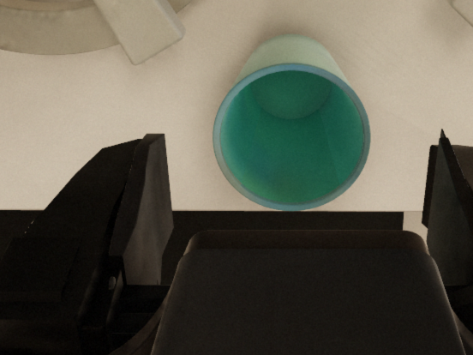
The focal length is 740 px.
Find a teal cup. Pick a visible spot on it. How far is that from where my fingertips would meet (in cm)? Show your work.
Where the fingertips would meet: pixel (297, 173), depth ≈ 15.3 cm
Teal cup: pixel (262, 137), depth ≈ 22.4 cm
Forward = object depth − fingertip depth = 22.4 − 15.3 = 7.1 cm
Right of the fingertips ≈ -0.9 cm
Down from the fingertips ≈ -0.6 cm
Straight-line distance = √(forward² + right² + down²) = √(7.1² + (-0.9)² + (-0.6)²) = 7.2 cm
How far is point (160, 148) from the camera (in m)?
0.142
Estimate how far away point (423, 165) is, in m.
0.250
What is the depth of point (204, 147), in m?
0.248
